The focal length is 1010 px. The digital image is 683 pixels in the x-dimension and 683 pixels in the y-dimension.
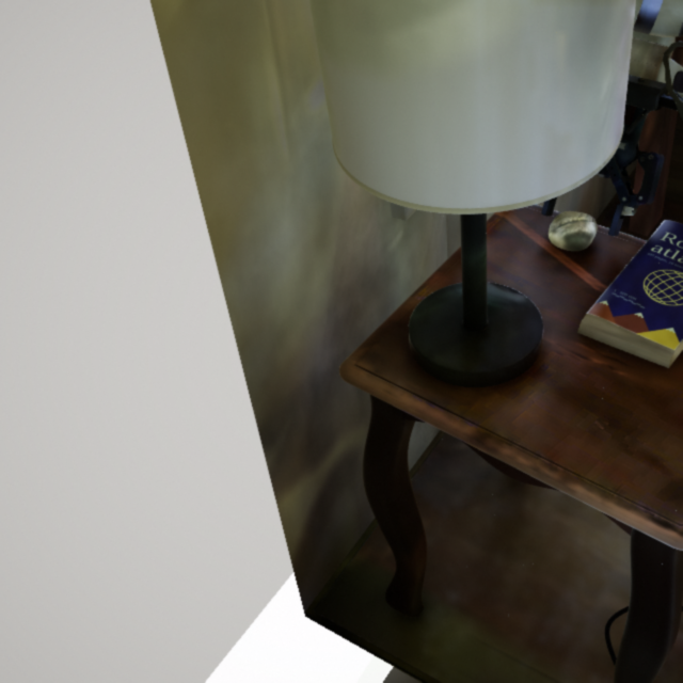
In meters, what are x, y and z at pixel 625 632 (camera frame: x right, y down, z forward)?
(0.305, 0.312, 1.082)

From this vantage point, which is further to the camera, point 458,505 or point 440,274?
point 458,505

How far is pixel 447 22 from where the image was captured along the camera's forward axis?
0.724 meters

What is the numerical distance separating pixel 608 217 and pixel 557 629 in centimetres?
94.1

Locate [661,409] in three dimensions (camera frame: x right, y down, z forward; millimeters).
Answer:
(324, 69, 1024)

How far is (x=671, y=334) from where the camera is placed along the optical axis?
105.8 cm

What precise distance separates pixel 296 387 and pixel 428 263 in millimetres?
316

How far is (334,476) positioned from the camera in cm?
140.6

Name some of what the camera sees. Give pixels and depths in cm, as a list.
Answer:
- stone (566, 233): 119.9 cm
- table lamp (399, 129): 80.7 cm

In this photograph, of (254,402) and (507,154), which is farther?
(254,402)

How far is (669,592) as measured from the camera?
1.010 m

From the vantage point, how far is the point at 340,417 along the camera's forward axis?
4.462ft

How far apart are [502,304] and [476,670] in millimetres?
567

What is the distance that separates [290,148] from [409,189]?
0.780 ft

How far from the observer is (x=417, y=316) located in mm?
1124

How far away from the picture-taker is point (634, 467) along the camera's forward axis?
97.5cm

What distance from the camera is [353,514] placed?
1509 millimetres

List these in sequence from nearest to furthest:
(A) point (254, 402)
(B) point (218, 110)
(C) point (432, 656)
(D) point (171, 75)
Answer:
(D) point (171, 75) → (B) point (218, 110) → (A) point (254, 402) → (C) point (432, 656)
